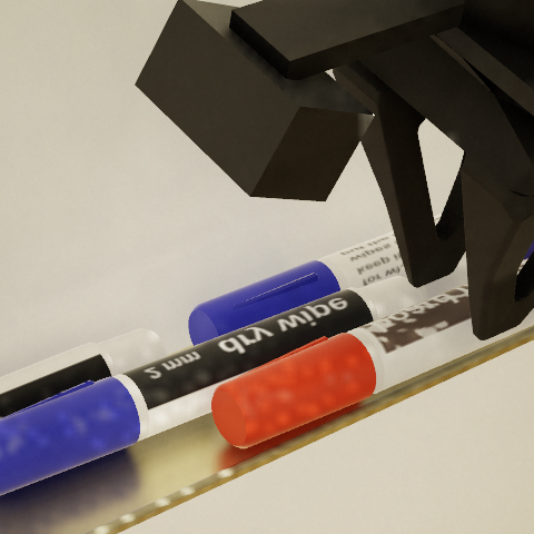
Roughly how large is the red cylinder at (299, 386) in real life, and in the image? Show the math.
Real span ≈ 4.4 cm
Endpoints: (214, 423), (370, 356)
Apparent span = √((370 - 214)² + (423 - 356)²) = 170 px
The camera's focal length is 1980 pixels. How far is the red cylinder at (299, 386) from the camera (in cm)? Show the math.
Distance from the camera = focal length × real span / apparent span = 1980 × 4.4 / 170 = 51.2 cm
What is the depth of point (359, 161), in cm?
56.4
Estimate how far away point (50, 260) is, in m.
0.507
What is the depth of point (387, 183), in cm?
49.7
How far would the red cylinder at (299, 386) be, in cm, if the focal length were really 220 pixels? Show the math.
Distance from the camera = focal length × real span / apparent span = 220 × 4.4 / 170 = 5.7 cm
